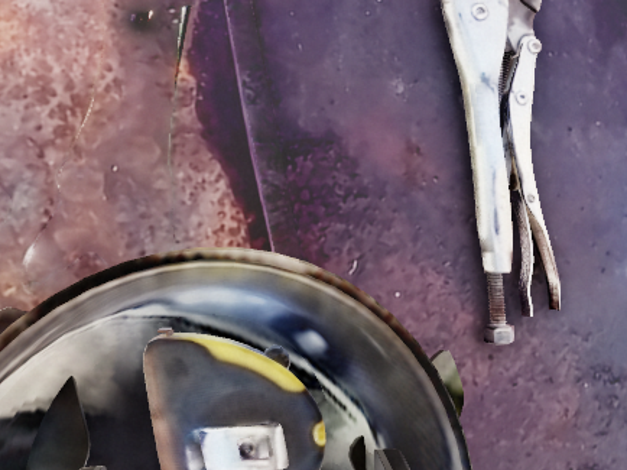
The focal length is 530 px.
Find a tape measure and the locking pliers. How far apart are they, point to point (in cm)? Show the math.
Tape measure: at (243, 396), depth ≈ 20.9 cm
Locking pliers: at (503, 64), depth ≈ 29.5 cm
Gap across the image ≈ 21.7 cm
Depth gap = 29.5 - 20.9 = 8.6 cm
Total distance = √(gap across the image² + depth gap²) = √(21.7² + 8.6²) = 23.3 cm
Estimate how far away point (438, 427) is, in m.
0.18
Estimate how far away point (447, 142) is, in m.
0.30
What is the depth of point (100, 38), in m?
0.27
